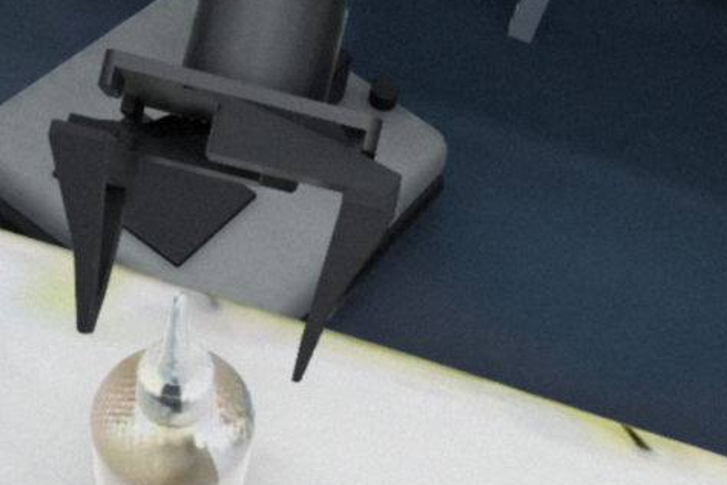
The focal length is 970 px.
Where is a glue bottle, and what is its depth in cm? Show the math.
Position in the image: (169, 471)
Opposite edges: (93, 455), (250, 455)
Size in pixels = 250 - 93 = 157 px
Real size ≈ 5.6 cm
Distance = focal length × real size / size in pixels = 970 × 5.6 / 157 = 34.6 cm
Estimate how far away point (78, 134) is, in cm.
33.9
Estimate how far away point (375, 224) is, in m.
0.35
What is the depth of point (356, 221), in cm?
35.2
